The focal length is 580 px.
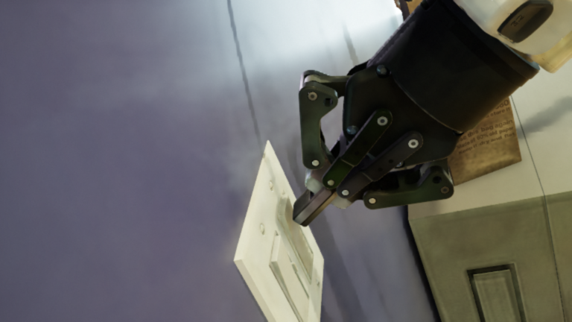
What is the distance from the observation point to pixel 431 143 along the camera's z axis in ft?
1.184

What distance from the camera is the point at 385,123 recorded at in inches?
13.69

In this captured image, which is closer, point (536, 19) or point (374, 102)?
point (536, 19)

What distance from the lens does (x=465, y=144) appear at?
1011 millimetres

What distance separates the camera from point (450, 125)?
1.068 ft

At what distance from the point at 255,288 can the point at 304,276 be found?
0.292 ft

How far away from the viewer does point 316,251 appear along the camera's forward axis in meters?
0.465

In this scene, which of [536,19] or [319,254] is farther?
[319,254]

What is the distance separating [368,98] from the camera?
1.138 feet

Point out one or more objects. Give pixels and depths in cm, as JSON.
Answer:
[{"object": "light switch", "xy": [284, 212], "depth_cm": 39.9}]

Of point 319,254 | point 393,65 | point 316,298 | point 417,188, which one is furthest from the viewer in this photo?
point 319,254

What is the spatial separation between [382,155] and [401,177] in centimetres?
3.8

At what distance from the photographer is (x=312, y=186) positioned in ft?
1.274

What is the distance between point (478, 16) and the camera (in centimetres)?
24.8

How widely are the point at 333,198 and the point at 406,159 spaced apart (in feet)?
0.184

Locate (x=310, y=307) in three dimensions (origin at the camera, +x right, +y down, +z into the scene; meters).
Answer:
(0.017, 0.105, 0.413)

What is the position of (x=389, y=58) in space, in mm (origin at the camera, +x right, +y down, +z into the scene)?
(60, -59, 330)

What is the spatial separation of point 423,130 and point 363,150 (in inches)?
1.52
